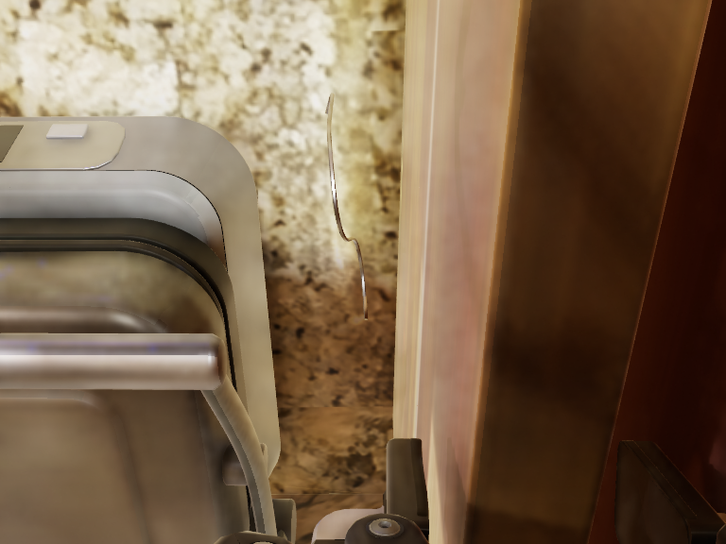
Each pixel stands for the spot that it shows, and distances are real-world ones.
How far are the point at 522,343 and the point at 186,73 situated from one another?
355mm

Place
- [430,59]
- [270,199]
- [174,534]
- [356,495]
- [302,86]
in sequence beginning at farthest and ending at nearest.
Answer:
[356,495] → [270,199] → [302,86] → [174,534] → [430,59]

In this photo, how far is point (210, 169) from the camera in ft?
1.325

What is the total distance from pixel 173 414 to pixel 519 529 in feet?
0.833

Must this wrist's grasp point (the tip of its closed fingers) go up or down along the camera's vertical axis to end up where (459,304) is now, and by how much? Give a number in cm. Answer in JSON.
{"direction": "up", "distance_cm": 3.7}

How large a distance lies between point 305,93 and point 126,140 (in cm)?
10.0

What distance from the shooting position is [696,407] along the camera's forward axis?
162 mm

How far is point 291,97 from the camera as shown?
0.431m

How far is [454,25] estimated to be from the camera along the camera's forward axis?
165 millimetres

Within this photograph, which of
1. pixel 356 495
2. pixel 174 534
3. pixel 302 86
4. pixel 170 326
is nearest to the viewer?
pixel 170 326

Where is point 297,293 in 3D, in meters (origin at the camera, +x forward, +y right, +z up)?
(0.498, -0.042, -0.014)

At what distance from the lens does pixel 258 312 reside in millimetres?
467

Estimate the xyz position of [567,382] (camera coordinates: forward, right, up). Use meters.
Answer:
(0.119, 0.032, -0.017)

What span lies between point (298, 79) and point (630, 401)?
284 mm

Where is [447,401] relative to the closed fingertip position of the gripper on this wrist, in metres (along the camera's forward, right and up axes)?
(0.008, -0.014, 0.015)

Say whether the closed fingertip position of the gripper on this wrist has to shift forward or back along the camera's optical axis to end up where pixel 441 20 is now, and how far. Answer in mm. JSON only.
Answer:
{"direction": "forward", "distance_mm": 31}

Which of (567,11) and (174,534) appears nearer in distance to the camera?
(567,11)

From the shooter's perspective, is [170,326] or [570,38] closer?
[570,38]

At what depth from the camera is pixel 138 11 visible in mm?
410

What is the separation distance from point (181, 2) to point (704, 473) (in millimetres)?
351

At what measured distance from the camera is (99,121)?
16.36 inches

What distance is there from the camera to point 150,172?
1.264ft

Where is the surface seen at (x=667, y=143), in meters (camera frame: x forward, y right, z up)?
(0.099, 0.039, 0.016)

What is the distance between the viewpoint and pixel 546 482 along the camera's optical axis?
13.0cm

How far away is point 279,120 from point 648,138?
35.7cm

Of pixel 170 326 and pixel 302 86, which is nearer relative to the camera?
pixel 170 326

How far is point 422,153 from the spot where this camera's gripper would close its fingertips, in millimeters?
132
